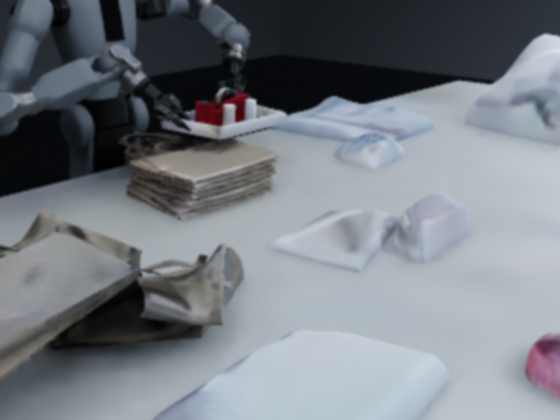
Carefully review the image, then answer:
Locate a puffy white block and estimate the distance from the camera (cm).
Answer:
[354,408], 108.7 cm

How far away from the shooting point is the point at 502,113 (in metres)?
2.739

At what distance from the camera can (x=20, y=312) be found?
1136mm

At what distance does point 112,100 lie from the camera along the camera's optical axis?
2432 mm

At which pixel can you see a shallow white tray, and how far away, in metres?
(212, 130), 2.165 metres

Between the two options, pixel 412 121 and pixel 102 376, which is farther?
pixel 412 121

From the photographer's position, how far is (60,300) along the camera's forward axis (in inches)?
46.30

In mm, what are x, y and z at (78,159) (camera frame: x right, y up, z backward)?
(-674, 169, -2494)

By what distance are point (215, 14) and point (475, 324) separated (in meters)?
1.670

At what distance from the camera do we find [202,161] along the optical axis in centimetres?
209.1

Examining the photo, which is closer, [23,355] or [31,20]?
[23,355]

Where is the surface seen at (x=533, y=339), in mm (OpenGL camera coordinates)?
(461, -235, -1353)

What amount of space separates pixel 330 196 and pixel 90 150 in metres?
0.843

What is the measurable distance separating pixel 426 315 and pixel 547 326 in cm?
22.4

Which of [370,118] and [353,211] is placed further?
[370,118]

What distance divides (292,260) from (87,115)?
103.2 centimetres

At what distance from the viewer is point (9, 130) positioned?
2.134 metres

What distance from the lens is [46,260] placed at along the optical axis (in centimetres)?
125.1

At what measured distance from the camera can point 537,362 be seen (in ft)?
3.990
